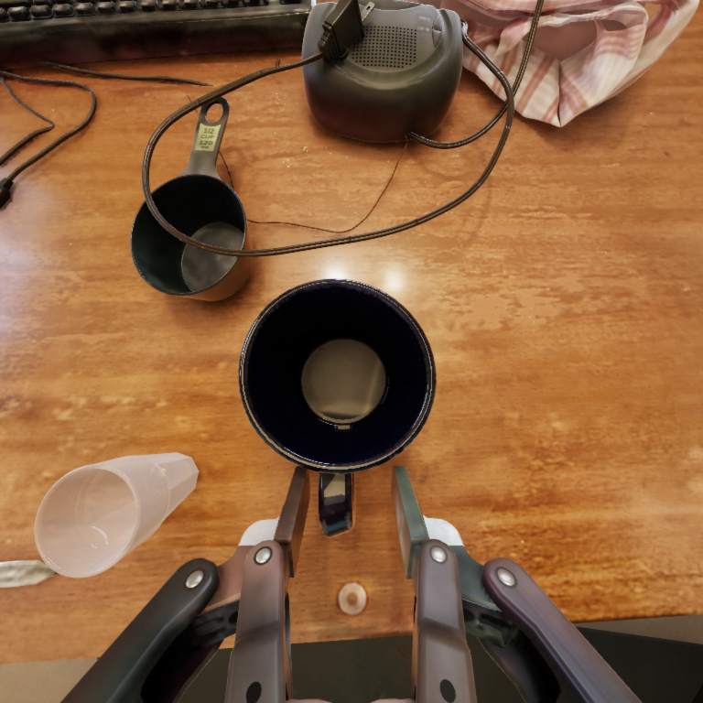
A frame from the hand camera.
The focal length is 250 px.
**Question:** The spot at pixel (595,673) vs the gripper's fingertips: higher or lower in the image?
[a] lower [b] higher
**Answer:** [a] lower

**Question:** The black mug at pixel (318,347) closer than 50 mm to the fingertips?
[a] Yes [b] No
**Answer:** [b] No

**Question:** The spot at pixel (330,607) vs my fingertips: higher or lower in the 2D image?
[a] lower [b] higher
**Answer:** [a] lower

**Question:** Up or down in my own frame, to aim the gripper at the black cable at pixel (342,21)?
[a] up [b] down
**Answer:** [a] up

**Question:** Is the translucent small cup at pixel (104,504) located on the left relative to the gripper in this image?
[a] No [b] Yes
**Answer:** [b] Yes

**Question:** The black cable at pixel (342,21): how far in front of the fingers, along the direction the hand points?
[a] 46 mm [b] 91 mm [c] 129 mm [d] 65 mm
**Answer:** [c] 129 mm

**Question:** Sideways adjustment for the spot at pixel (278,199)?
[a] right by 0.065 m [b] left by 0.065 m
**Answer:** [b] left by 0.065 m

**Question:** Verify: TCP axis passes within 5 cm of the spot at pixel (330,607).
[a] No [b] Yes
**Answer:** [a] No

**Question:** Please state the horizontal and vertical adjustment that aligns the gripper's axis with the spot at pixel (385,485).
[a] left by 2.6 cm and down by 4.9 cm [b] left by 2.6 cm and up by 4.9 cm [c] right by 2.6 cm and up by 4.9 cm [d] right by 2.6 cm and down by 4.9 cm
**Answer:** [d] right by 2.6 cm and down by 4.9 cm

